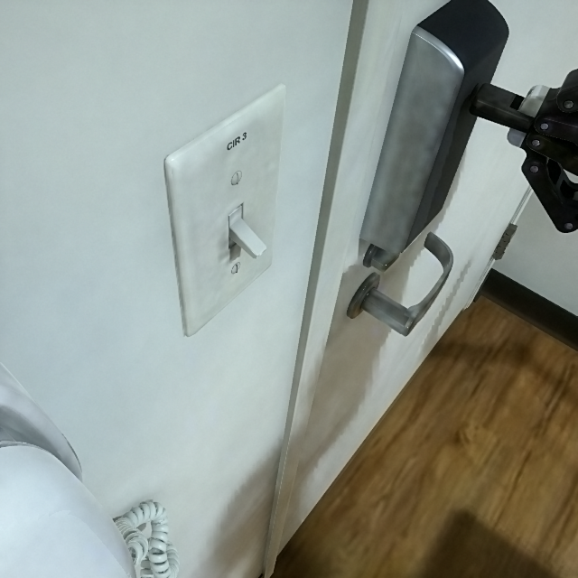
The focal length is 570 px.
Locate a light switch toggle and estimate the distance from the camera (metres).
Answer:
[244, 240], 0.263 metres

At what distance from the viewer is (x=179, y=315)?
0.279 m

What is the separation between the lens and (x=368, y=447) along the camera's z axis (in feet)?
4.719

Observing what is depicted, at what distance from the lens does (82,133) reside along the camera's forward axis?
0.169m

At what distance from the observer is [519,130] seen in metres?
0.351

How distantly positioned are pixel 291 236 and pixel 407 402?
1.269 metres

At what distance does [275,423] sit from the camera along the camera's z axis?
22.02 inches

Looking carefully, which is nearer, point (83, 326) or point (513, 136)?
point (83, 326)

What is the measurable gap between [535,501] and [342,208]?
129.6 cm

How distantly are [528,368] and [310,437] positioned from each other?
1057 mm

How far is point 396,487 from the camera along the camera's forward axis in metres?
1.382

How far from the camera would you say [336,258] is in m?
0.405

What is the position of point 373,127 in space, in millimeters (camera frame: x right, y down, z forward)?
(48, -92, 329)

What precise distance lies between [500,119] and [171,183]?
0.759 ft

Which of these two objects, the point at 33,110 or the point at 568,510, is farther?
the point at 568,510

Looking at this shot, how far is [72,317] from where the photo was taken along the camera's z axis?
213mm

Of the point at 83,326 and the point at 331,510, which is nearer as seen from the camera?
the point at 83,326

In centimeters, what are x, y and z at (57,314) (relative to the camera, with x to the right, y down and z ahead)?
(-8.2, 0.9, 20.5)
